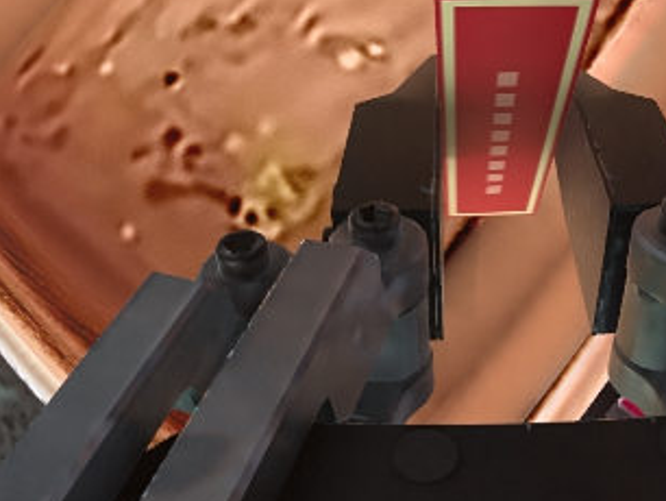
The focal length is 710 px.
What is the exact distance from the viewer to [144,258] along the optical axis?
272mm

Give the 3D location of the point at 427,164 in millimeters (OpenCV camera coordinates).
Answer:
(11, -10, 83)

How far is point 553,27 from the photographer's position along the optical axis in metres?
0.078

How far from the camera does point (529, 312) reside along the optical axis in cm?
22.1

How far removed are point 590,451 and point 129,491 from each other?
0.108 feet

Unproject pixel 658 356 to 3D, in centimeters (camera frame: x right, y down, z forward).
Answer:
(3.5, 1.2, 7.0)

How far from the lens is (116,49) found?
31.1 cm

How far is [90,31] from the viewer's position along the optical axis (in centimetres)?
32.0

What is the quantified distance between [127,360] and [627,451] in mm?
37

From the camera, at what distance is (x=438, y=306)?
0.276 feet

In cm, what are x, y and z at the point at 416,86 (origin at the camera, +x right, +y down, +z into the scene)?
(1.2, -2.5, 10.4)

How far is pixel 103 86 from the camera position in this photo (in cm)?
30.6

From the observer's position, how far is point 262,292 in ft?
0.216

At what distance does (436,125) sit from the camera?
0.295 ft

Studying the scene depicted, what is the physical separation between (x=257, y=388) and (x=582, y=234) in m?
0.058
